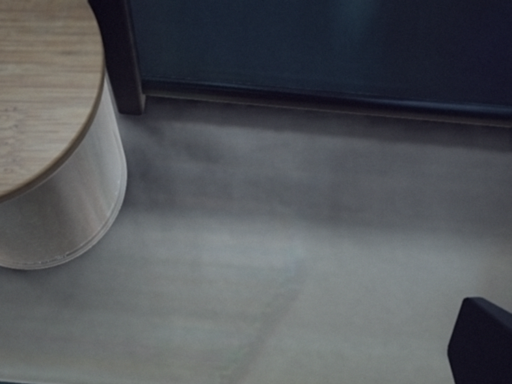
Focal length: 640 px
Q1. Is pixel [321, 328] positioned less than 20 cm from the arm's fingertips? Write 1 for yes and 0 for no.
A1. 1

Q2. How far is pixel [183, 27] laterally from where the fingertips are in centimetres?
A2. 0.5 to the right

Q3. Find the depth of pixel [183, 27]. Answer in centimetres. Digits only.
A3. 23.0

